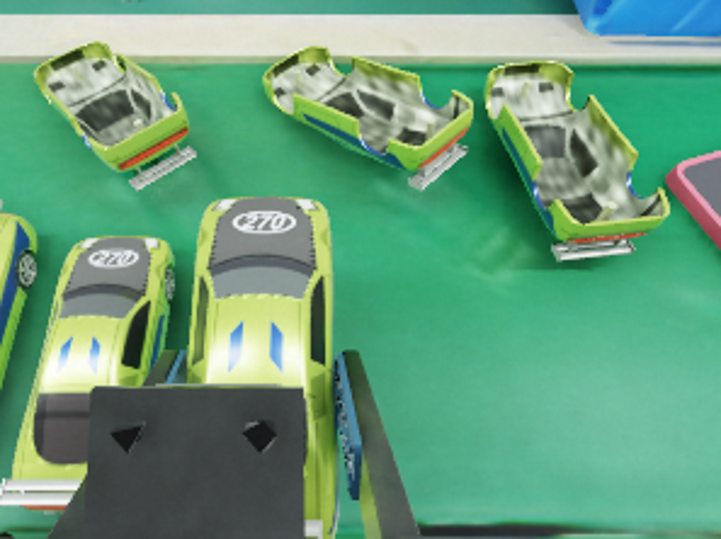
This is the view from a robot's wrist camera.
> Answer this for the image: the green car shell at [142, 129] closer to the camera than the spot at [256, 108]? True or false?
True
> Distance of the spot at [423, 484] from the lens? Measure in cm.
22.9 cm
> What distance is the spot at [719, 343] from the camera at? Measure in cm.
28.6 cm
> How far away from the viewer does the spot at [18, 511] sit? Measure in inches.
7.7 in
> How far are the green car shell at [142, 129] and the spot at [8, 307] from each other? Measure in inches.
4.6 in
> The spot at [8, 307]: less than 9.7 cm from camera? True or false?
False
